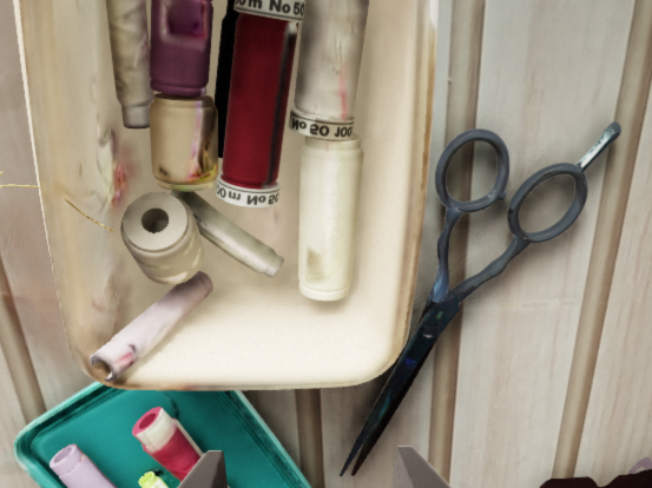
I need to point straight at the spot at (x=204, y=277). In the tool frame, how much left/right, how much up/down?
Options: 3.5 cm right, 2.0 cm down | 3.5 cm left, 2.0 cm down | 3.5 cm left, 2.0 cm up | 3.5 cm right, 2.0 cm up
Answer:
3.5 cm left, 2.0 cm down
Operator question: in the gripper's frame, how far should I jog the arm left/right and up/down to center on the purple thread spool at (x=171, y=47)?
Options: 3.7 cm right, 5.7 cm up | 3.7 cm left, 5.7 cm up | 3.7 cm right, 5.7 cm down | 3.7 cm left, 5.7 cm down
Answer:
3.7 cm left, 5.7 cm up
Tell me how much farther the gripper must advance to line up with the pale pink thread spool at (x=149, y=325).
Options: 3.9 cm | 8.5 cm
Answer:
8.5 cm
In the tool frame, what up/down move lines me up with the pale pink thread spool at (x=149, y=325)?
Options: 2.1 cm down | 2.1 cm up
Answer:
2.1 cm down
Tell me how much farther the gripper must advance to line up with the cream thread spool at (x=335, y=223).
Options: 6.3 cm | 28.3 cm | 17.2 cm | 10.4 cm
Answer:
10.4 cm
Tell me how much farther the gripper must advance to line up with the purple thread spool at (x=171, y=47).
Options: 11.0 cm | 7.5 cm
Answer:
11.0 cm
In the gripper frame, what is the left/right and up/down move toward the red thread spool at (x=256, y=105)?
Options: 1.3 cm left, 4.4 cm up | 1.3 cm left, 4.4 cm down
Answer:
1.3 cm left, 4.4 cm up
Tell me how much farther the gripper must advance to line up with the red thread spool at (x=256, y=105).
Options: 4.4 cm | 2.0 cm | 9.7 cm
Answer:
9.7 cm
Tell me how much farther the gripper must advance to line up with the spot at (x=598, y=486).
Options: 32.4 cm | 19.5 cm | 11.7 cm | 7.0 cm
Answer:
11.7 cm
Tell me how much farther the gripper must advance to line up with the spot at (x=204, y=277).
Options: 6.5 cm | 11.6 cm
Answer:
11.6 cm
